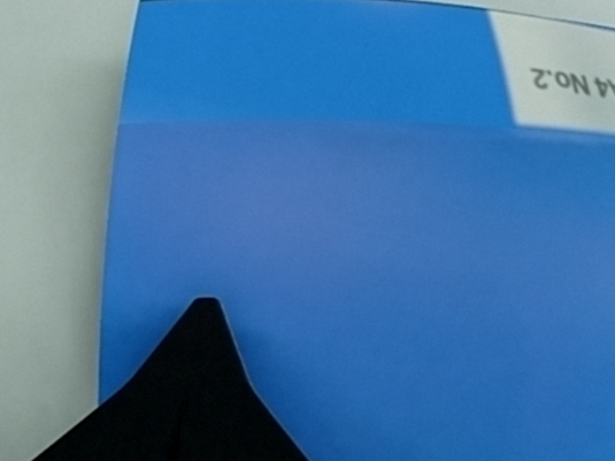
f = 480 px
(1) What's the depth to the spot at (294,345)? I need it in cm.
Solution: I'd say 9.5 centimeters.
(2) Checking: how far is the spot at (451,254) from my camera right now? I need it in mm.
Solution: Maybe 101 millimeters.
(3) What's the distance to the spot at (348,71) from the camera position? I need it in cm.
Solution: The camera is 10.9 centimeters from the spot at (348,71).
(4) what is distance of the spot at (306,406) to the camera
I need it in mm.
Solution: 93 millimeters, roughly.
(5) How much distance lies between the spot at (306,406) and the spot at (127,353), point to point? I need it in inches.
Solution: Looks like 1.5 inches.
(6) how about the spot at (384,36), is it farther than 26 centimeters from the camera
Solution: no
